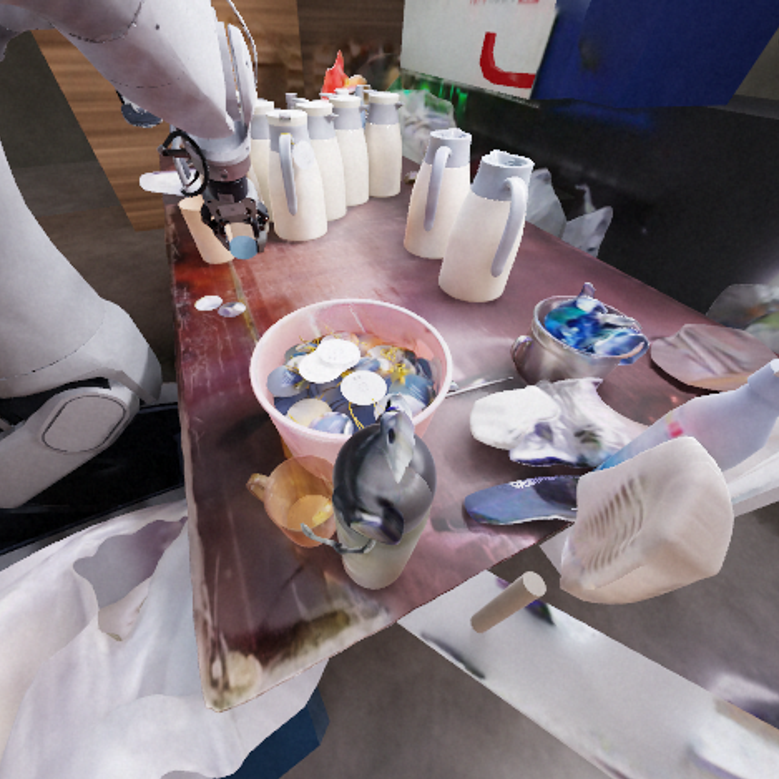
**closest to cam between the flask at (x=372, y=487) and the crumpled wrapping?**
Pretty sure it's the flask.

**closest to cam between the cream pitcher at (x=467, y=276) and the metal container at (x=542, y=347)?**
Pretty sure it's the metal container.

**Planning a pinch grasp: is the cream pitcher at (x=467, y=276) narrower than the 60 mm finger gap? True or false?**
False

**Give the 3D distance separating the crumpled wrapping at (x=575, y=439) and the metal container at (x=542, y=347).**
Roughly 143 mm.

